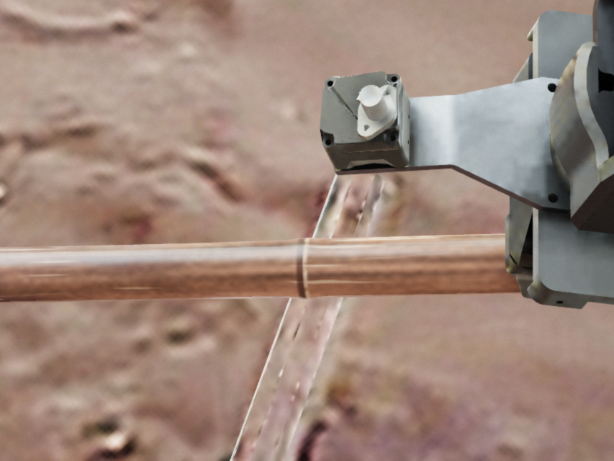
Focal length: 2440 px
1. depth from camera for the long thin bar seen at x=280, y=379
Roughly is fine.
The camera is 97 centimetres from the long thin bar seen at x=280, y=379.
2. depth from camera for the point at x=214, y=297
Roughly is fine.
The camera is 91 centimetres from the point at x=214, y=297.
3. depth from camera for the point at x=515, y=246
Roughly is fine.
The camera is 81 centimetres from the point at x=515, y=246.
4. depth from camera for the point at x=599, y=18
Roughly is fine.
The camera is 77 centimetres from the point at x=599, y=18.
